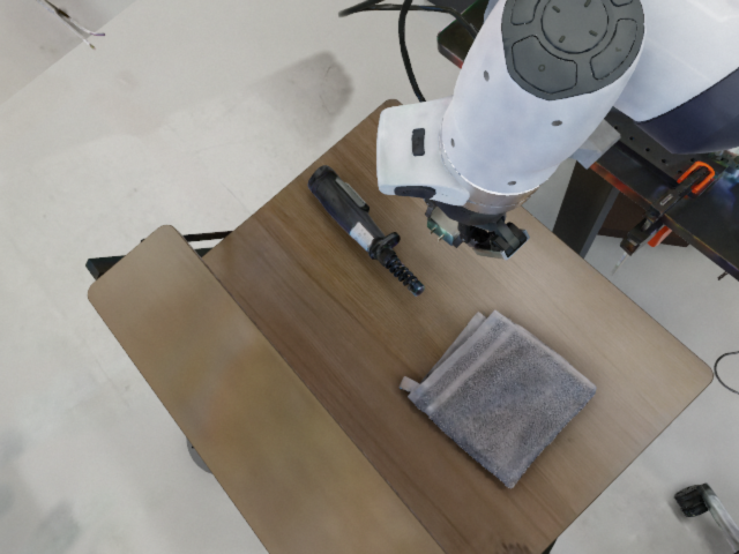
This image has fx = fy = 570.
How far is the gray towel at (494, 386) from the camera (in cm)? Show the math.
Actual size ≈ 17.8 cm
Opposite edges: (449, 346), (553, 439)
Size in the image = √((553 − 449)² + (439 − 346)²) = 140 px
Depth = focal length × actual size / size in the image = 570 × 17.8 / 140 = 72.5 cm
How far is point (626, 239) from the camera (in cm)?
79.6
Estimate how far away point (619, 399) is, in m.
0.744
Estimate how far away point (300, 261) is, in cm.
87.4
